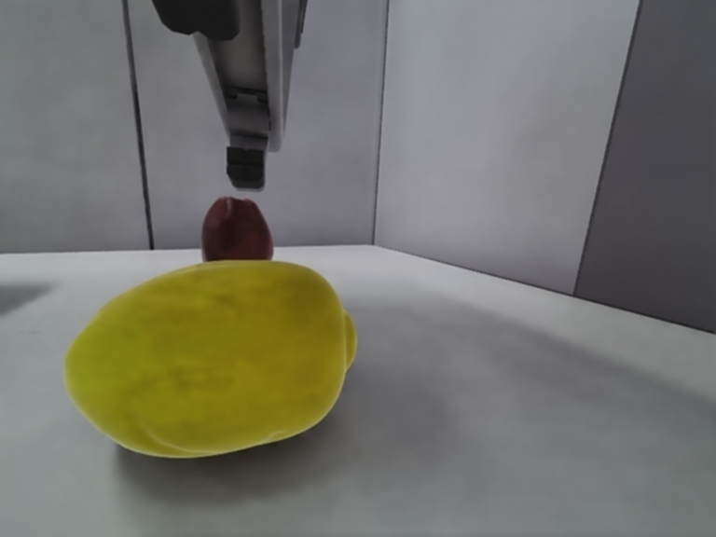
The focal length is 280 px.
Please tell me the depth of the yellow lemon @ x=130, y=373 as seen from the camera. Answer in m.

0.061 metres

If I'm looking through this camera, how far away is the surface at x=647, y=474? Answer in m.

0.087 metres

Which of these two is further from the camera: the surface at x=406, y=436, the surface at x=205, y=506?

the surface at x=406, y=436

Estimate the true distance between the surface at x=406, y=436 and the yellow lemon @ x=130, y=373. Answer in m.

0.085 metres

